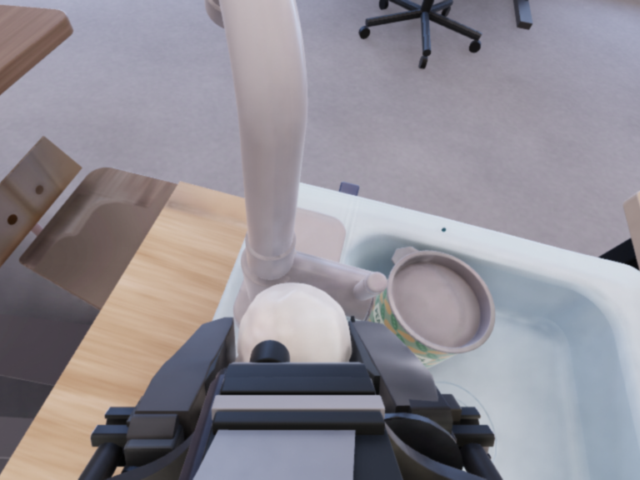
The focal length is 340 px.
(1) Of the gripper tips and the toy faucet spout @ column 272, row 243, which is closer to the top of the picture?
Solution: the toy faucet spout @ column 272, row 243
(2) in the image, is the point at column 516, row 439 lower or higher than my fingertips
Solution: lower
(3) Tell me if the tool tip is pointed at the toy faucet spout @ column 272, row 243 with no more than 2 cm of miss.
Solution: nope
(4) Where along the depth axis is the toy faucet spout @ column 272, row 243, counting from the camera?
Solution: roughly 13.3 cm
